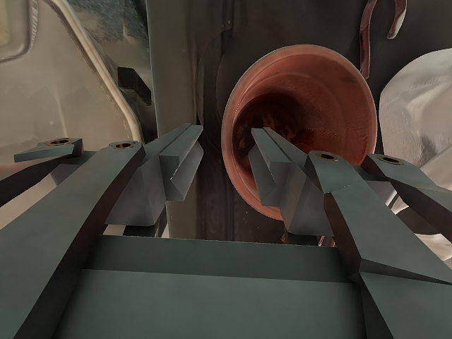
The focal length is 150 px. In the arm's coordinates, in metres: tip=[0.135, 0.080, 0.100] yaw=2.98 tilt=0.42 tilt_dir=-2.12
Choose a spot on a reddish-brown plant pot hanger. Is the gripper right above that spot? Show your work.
Reddish-brown plant pot hanger: at (371, 3)
Where the gripper would land: (218, 145)
Error right in the image ≈ 0.152 m
Error up in the image ≈ 0.157 m
Image right, in the arm's axes = (cos(yaw), sin(yaw)) = (cos(2.98), sin(2.98)) = (-0.987, 0.161)
Image up, in the arm's axes = (-sin(yaw), cos(yaw)) = (-0.161, -0.987)
Move = error right × image right + error up × image up = 0.152 × (-0.987, 0.161) + 0.157 × (-0.161, -0.987) = (-0.175, -0.130) m
New position = tip + move = (0.135, 0.080) + (-0.175, -0.130) = (-0.040, -0.050) m
Distance to move = √((-0.175)² + (-0.130)²) = 0.218 m
Lined up (within 0.02 m)? 0.218 ≥ 0.02, so no
